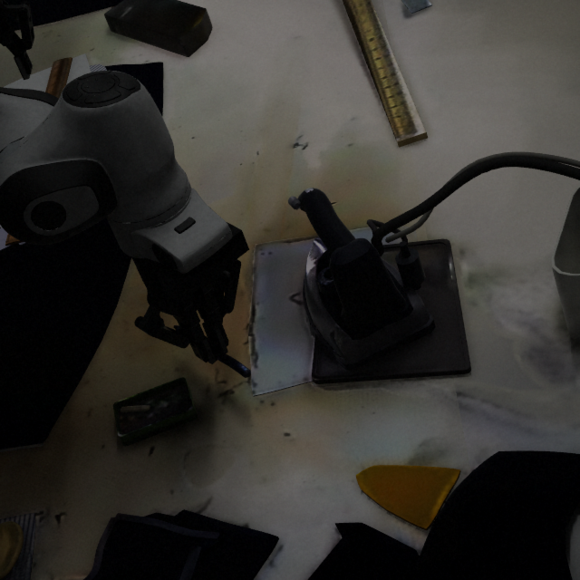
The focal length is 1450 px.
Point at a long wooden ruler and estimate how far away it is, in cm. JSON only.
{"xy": [366, 22], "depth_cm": 203.5}
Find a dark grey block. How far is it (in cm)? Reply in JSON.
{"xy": [177, 37], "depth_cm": 210.6}
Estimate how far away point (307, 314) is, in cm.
159.4
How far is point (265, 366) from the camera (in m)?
1.57
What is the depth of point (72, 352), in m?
1.68
